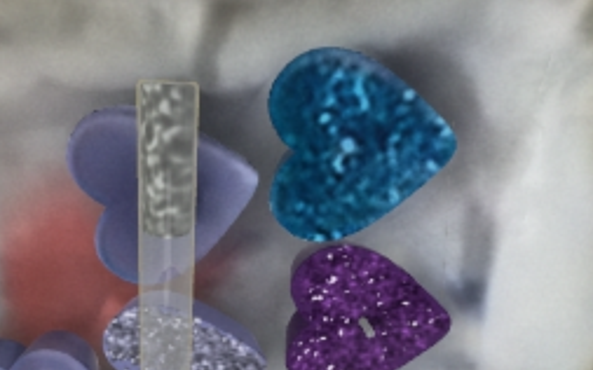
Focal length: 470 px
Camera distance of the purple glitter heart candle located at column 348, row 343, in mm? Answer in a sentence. Measured from the camera, the purple glitter heart candle located at column 348, row 343 is 109 millimeters away.
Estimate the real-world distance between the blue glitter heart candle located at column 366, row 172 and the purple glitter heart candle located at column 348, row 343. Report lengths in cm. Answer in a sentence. The estimated distance from the purple glitter heart candle located at column 348, row 343 to the blue glitter heart candle located at column 366, row 172 is 4 centimeters.
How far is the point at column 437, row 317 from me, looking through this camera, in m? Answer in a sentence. The z-distance from the camera to the point at column 437, row 317 is 0.11 meters.
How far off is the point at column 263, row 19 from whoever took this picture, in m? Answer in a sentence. From the lens, the point at column 263, row 19 is about 0.08 meters away.
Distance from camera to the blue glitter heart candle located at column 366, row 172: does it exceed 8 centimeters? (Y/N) Y
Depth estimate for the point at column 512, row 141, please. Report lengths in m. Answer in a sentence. The z-distance from the camera to the point at column 512, row 141 is 0.11 meters.
